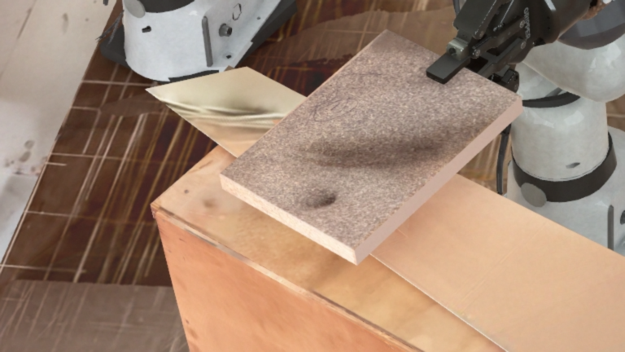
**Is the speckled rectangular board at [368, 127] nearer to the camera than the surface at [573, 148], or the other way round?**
The speckled rectangular board at [368, 127]

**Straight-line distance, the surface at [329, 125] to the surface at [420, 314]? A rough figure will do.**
Approx. 0.2 m

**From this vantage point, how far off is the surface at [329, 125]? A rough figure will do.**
Approx. 2.2 m

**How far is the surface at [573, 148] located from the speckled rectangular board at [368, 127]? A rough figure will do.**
Approx. 0.7 m

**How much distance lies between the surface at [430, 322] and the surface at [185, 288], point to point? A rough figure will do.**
Approx. 0.3 m

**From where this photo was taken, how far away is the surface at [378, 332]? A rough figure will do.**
Approx. 2.1 m

